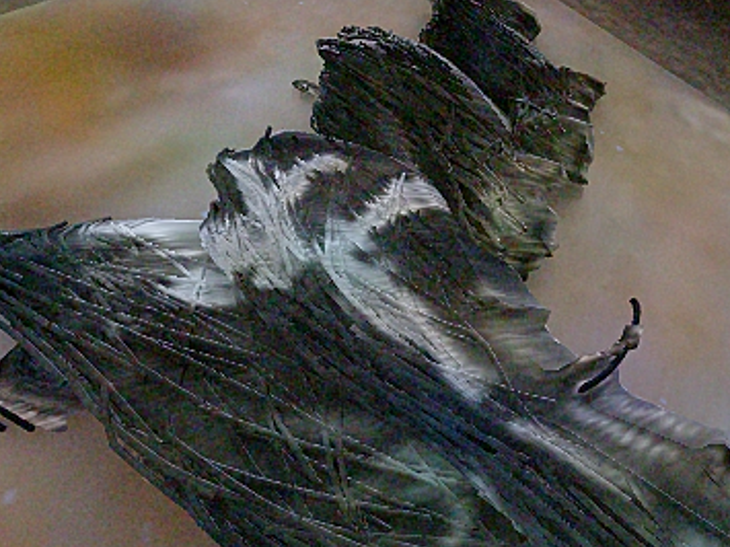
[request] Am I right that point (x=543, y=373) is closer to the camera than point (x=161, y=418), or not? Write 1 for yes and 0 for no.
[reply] 0
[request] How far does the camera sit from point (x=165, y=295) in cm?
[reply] The camera is separated from point (x=165, y=295) by 12.5cm.
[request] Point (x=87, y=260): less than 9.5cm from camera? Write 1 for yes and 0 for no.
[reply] 0
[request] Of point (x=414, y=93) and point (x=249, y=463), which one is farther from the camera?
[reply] Between point (x=249, y=463) and point (x=414, y=93), the greater distance from the camera belongs to point (x=414, y=93).
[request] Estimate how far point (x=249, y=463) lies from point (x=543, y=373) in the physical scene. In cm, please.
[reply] The straight-line distance between point (x=543, y=373) and point (x=249, y=463) is 7.0cm.
